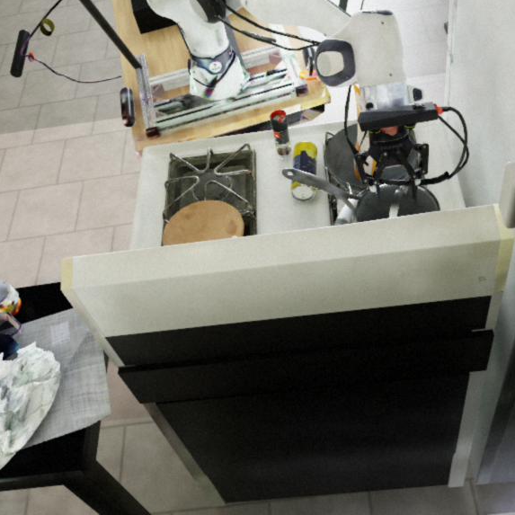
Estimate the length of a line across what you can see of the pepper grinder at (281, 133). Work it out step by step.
True size ~ 12.2 cm
Edge pixels: (276, 109), (286, 158)
Apparent size = sqrt((286 - 276)**2 + (158 - 109)**2) = 50 px
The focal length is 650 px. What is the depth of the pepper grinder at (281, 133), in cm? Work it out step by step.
Depth = focal length * true size / apparent size = 650 * 12.2 / 50 = 158.6 cm
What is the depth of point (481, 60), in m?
1.260
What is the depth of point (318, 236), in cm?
109.1
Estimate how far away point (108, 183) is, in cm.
296.3
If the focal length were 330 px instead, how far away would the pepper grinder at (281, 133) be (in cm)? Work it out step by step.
Depth = focal length * true size / apparent size = 330 * 12.2 / 50 = 80.5 cm
